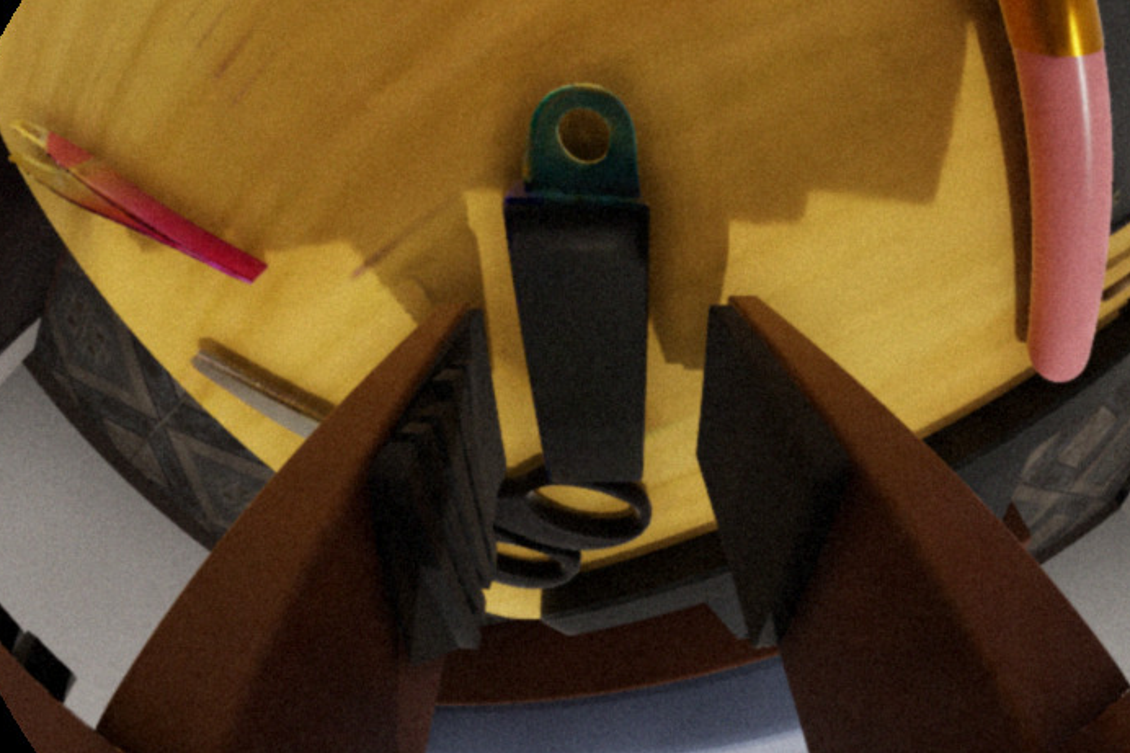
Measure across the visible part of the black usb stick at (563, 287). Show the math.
True size ~ 1.8 cm
Opposite edges: (514, 294), (648, 275)
Apparent size = sqrt((648 - 514)**2 + (294 - 275)**2) = 135 px
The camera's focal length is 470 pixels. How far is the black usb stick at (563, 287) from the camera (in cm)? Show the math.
Distance from the camera = focal length * true size / apparent size = 470 * 1.8 / 135 = 6.3 cm
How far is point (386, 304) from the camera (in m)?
0.073
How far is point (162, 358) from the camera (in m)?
0.077
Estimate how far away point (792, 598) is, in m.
0.037
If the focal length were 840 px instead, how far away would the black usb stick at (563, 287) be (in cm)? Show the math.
Distance from the camera = focal length * true size / apparent size = 840 * 1.8 / 135 = 11.2 cm
